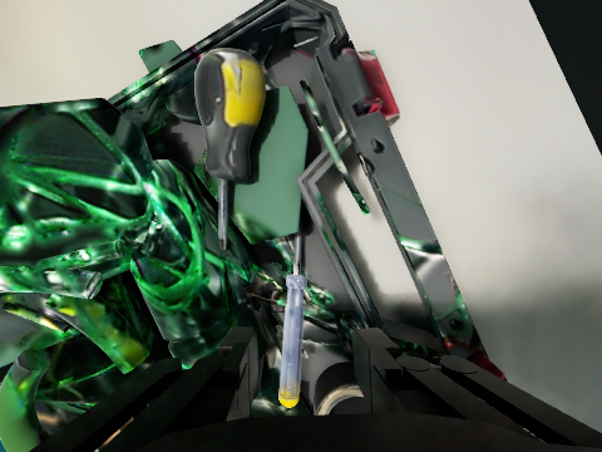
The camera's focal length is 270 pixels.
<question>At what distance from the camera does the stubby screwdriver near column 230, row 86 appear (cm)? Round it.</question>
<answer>About 12 centimetres.</answer>
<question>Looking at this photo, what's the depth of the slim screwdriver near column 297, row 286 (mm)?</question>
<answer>About 170 millimetres.</answer>
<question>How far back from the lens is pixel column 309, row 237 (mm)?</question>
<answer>About 185 millimetres.</answer>
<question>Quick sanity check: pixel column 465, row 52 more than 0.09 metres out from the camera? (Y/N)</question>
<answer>Y.</answer>
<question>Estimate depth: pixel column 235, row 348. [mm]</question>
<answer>About 71 millimetres.</answer>
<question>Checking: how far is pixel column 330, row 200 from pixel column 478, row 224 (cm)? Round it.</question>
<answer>About 10 centimetres.</answer>
